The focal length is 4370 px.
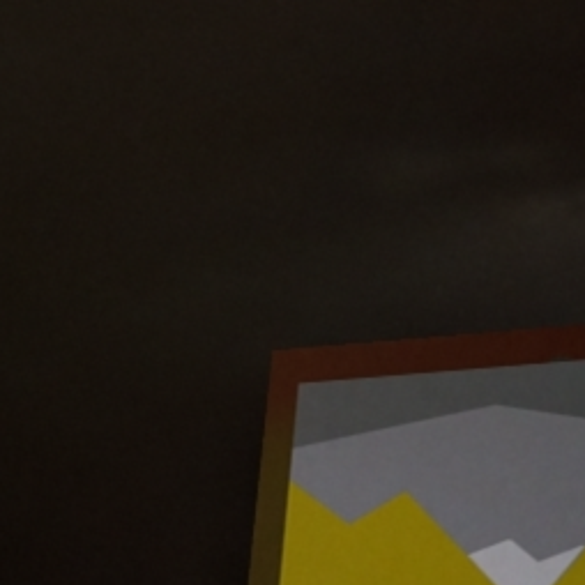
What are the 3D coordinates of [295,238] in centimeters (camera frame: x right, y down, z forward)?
(0.1, -1.1, 89.0)

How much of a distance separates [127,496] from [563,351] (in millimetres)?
86

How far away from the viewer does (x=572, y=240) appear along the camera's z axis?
87.6 cm

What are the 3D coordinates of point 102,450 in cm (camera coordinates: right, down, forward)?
(-3.6, 3.0, 82.9)

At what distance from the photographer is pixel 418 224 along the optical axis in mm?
889

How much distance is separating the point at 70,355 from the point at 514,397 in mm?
112

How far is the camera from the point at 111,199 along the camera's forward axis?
914 millimetres

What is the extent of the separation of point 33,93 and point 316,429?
0.648 ft

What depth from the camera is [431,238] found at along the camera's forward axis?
2.898ft

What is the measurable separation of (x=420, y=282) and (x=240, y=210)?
52 mm

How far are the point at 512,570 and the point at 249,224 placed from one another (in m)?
0.18

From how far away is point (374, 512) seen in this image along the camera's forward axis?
29.89 inches

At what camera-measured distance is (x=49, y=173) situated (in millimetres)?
927

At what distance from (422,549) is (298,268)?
0.467ft

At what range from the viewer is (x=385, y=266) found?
876 millimetres

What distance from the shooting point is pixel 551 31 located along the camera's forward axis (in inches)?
37.65

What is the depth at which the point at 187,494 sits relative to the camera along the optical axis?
812mm

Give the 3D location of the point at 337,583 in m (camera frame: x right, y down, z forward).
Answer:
(0.008, 0.049, 0.742)

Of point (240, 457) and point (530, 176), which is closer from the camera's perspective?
point (240, 457)
